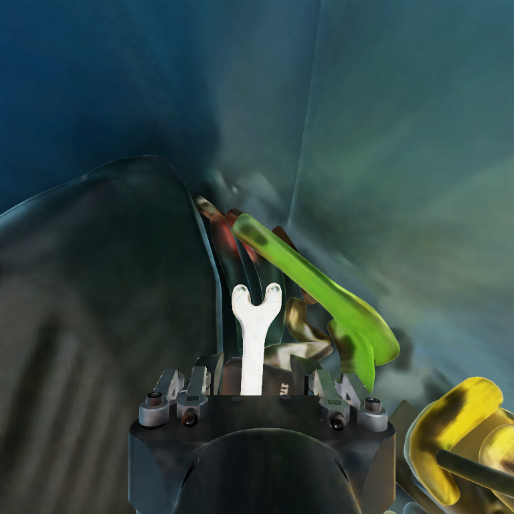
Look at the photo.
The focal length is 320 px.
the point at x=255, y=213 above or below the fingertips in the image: Above.
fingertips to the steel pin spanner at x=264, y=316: 7 millimeters to the right, 18 millimeters up and 57 millimeters forward.
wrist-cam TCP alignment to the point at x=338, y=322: 81 millimeters to the right and 9 millimeters up.
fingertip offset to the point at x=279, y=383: 19 millimeters to the right, 32 millimeters down and 33 millimeters forward.
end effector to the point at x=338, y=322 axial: 79 millimeters.
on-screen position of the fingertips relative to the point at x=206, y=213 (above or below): Below.
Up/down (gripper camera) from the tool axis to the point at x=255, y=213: Up.
